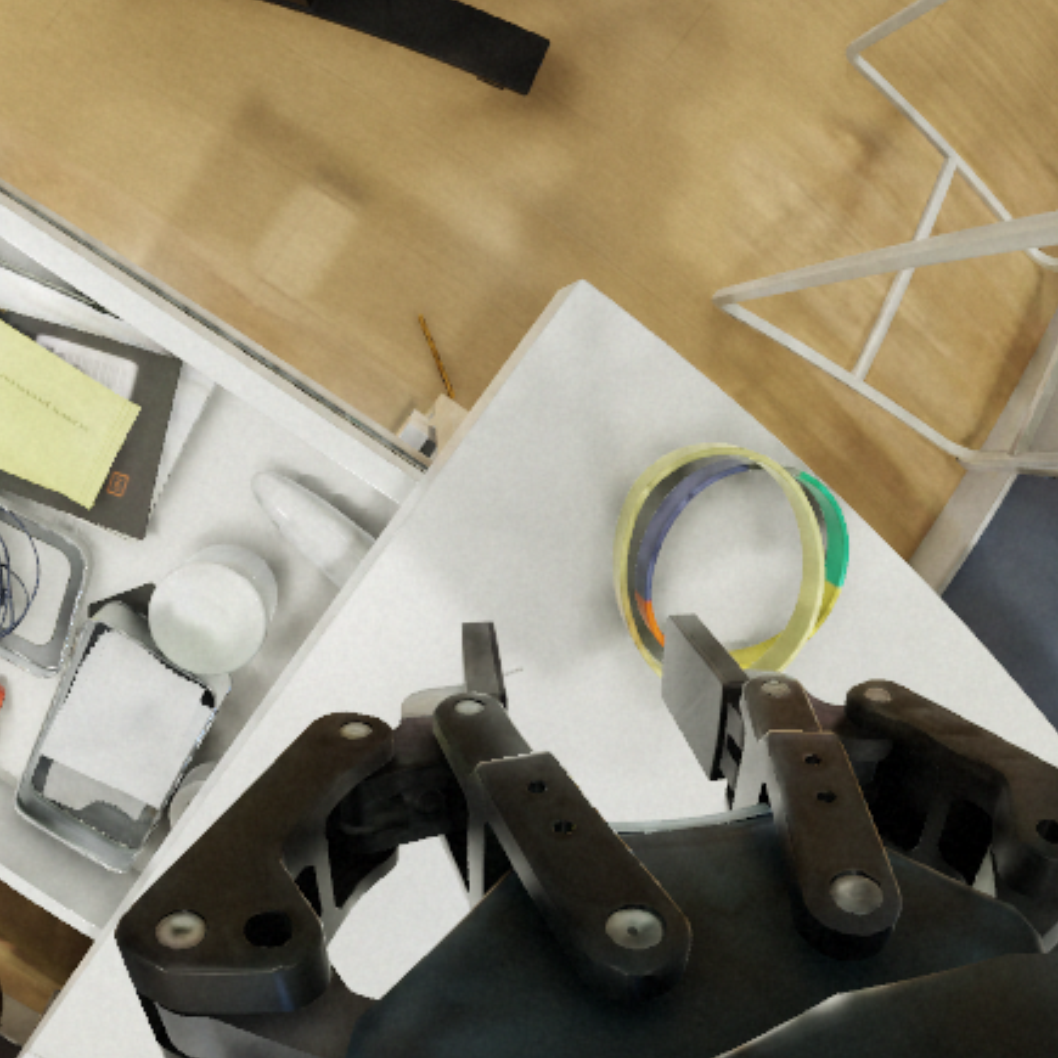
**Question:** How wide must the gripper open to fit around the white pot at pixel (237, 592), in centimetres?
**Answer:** approximately 6.5 centimetres

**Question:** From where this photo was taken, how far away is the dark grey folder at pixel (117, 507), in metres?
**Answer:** approximately 0.342 metres

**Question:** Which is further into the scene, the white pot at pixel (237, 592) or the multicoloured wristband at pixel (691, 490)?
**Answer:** the white pot

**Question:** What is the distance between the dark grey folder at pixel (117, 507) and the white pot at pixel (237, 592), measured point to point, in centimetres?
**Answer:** approximately 8.2 centimetres

